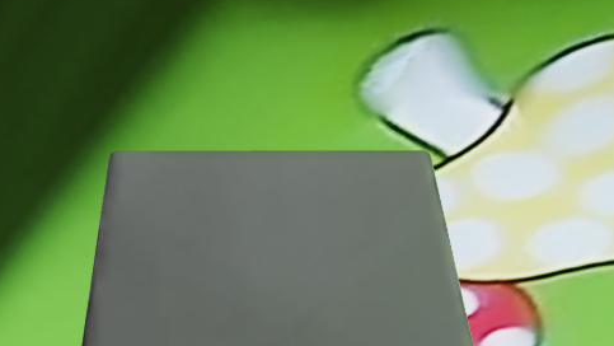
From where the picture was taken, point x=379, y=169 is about 5 in away.
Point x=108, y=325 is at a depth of 4 in.
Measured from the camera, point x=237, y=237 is 5 in away.
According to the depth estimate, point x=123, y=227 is 5 in from the camera.
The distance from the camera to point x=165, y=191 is 5 in.
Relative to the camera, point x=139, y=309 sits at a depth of 4 in.
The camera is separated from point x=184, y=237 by 5 in.
